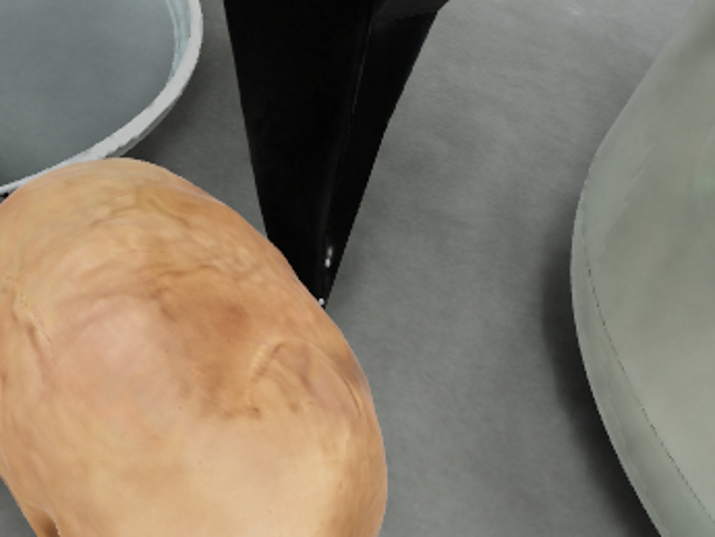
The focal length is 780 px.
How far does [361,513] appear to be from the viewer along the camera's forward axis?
0.107 m

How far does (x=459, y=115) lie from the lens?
27.5 cm

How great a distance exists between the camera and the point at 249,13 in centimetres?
14.6

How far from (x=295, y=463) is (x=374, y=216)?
132 mm

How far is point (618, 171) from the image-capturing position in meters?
0.171

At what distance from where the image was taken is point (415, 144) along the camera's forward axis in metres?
0.255

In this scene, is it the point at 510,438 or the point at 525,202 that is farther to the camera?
the point at 525,202

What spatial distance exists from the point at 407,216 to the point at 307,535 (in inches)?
5.46

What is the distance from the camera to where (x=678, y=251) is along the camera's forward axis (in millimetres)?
140

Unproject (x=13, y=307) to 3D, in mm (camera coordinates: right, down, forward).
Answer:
(-48, 6, 108)

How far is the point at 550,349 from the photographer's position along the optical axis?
0.667ft

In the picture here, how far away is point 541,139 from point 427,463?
14.8 cm

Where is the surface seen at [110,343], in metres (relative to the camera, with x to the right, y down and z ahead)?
(-0.032, 0.010, 0.100)

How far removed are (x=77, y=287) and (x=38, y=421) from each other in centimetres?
1.9

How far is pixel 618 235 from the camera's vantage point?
6.31 inches
